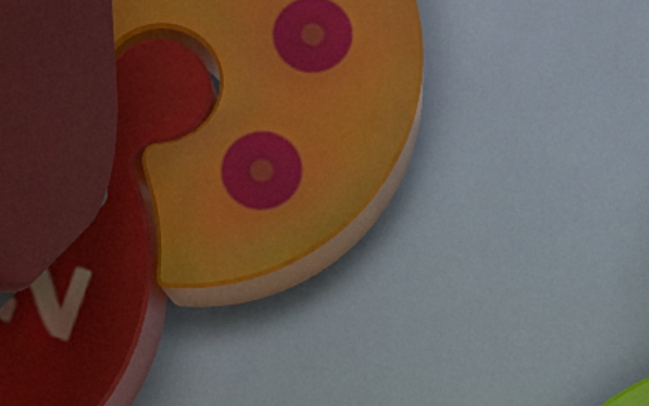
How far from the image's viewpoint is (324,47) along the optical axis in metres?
0.178

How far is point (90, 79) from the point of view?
0.442 ft

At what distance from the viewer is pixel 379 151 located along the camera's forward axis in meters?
0.175

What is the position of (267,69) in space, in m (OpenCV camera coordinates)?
(-0.006, -0.014, 0.177)

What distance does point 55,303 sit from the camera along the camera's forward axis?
173 millimetres

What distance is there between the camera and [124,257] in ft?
0.569

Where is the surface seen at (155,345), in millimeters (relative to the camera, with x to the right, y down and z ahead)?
(-18, 16, 182)

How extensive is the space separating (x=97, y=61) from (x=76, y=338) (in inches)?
1.74

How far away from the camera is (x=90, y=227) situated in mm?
174

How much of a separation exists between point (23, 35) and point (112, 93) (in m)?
0.021

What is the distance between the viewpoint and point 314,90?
177mm

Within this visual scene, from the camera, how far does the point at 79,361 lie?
171 mm

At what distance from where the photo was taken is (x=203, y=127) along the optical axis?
0.578ft

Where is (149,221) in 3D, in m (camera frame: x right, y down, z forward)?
(-0.019, 0.002, 0.177)
